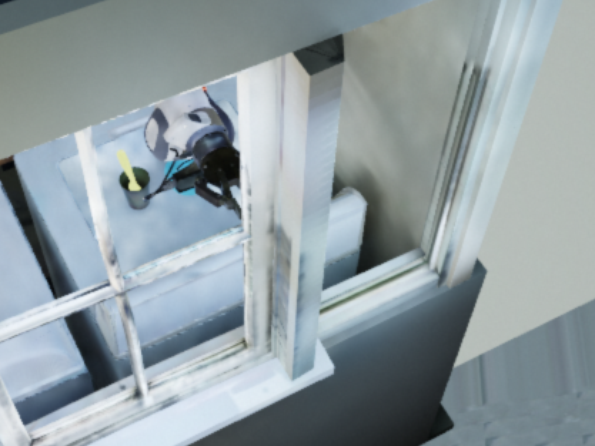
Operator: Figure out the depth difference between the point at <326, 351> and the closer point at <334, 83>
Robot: ~0.83 m.
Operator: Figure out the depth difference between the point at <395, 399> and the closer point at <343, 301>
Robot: ~0.51 m.
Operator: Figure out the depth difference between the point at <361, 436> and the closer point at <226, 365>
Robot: ~0.72 m.
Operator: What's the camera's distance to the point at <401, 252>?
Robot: ~2.52 m.
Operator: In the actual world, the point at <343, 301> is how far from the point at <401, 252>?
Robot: ~0.33 m.
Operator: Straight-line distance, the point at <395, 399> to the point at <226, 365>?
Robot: ~0.78 m.
